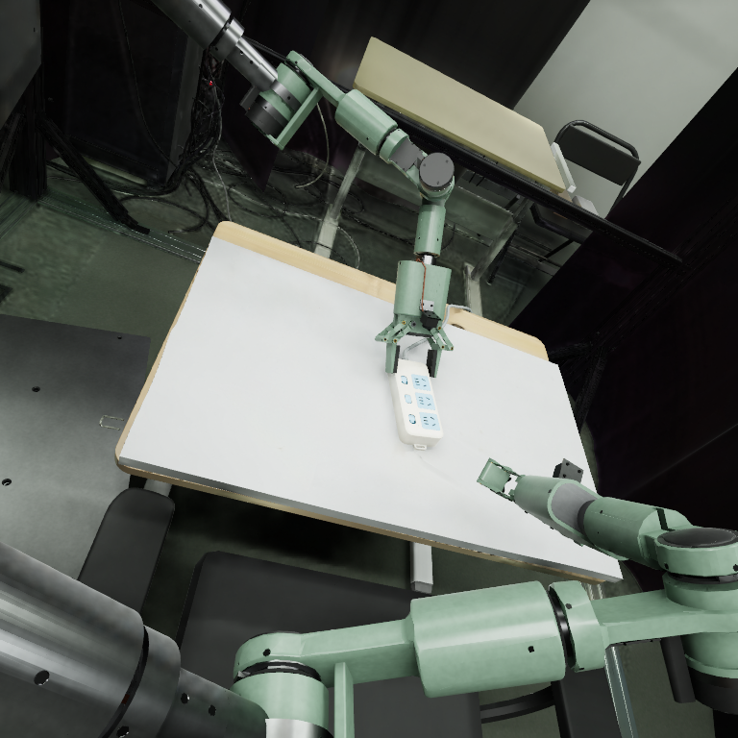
What's the camera depth reading for pixel [479, 147]? Measure in feet. Return JSON.
Answer:
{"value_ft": 5.6}
Who's farther from the camera here, pixel [153, 719] or the white power strip near [420, 411]? Return JSON.
Answer:
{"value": "white power strip near [420, 411]"}
For this image, is pixel [695, 725] less than 2ft away from the camera? Return JSON.
Answer:
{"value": false}
Depth estimate for pixel [7, 664], please. Measure in feet. Return JSON.
Answer:
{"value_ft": 0.7}
What distance separates pixel [618, 325] from the camera? Measure in feet. Return JSON.
Answer:
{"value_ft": 6.2}
Work out how far pixel [504, 279] is from the camera's viewpoint. Measure in feet. Return JSON.
Answer:
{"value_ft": 9.0}
How far into the scene is pixel [613, 457], counting from the camera? Measure in feet. Return JSON.
Answer:
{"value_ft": 6.5}
If you measured straight from the white power strip near [420, 411] to pixel [613, 457] with a ruler, what would you get? Measure in feet. Return JSON.
Answer:
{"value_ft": 4.6}
